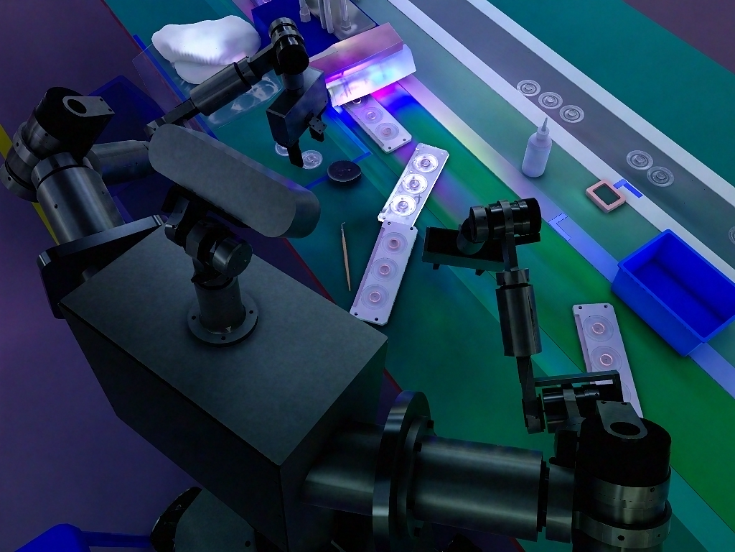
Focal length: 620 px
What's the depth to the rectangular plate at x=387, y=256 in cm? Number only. 122.7
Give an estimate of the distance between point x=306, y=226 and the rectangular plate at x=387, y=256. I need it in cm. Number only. 73.9
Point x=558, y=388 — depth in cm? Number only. 87.5
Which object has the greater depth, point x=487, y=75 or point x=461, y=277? point x=487, y=75
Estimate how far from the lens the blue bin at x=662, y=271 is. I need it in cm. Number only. 118.8
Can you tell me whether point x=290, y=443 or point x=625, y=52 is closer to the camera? point x=290, y=443
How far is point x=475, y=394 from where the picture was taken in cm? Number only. 108.4
